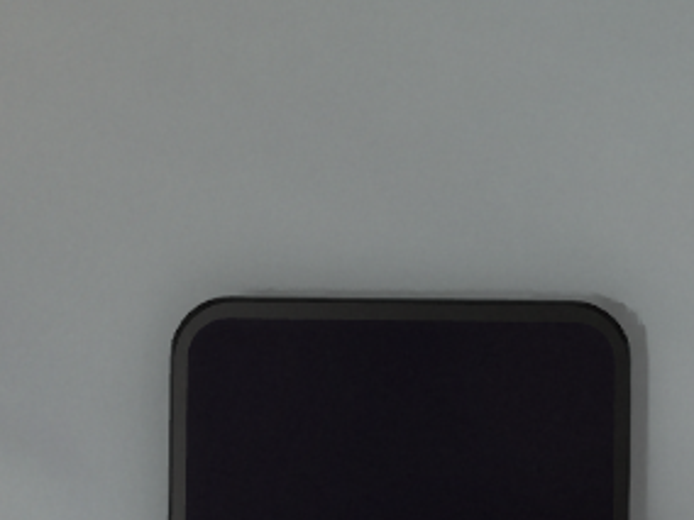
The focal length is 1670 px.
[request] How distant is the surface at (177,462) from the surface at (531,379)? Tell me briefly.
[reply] That's roughly 0.054 m.
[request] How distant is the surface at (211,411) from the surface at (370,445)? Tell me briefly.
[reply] That's roughly 0.024 m.
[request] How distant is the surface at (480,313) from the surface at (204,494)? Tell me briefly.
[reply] That's roughly 0.049 m.
